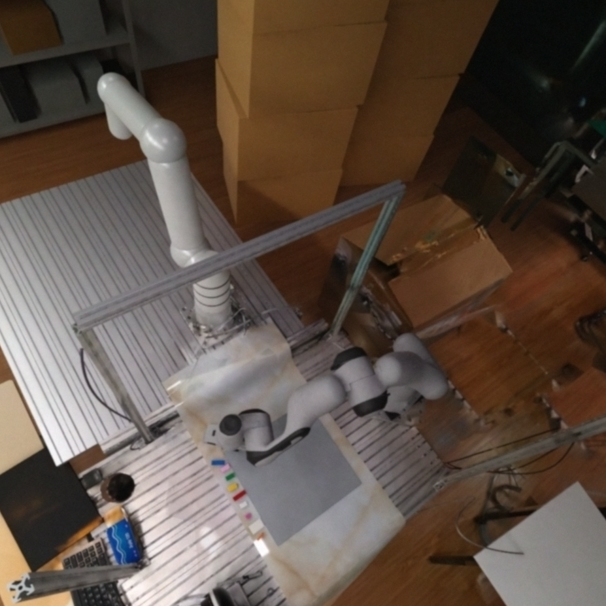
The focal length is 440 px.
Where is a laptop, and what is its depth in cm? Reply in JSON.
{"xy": [44, 530], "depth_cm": 141.9}
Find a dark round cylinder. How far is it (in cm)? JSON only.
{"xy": [116, 486], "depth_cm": 152.4}
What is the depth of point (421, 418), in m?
1.84
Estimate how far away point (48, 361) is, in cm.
161.0
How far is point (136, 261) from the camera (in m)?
1.88
